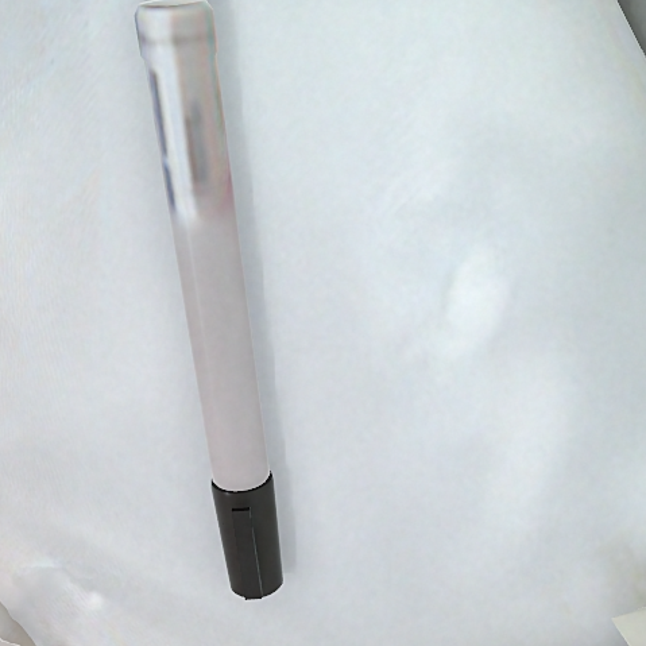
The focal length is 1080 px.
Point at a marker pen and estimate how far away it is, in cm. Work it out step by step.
Pixel: (190, 24)
Opposite edges: (175, 248), (239, 238)
Size in the image = sqrt((239 - 175)^2 + (248 - 238)^2) = 65 px
Actual size ≈ 1.4 cm
Depth = focal length * actual size / size in the image = 1080 * 1.4 / 65 = 23.3 cm
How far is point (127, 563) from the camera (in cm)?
29.6
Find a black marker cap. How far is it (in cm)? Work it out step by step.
Pixel: (242, 550)
Opposite edges: (221, 541), (279, 533)
Size in the image = sqrt((279 - 221)^2 + (541 - 533)^2) = 59 px
Actual size ≈ 1.5 cm
Depth = focal length * actual size / size in the image = 1080 * 1.5 / 59 = 27.5 cm
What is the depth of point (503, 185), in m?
0.25
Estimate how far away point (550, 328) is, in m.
0.27
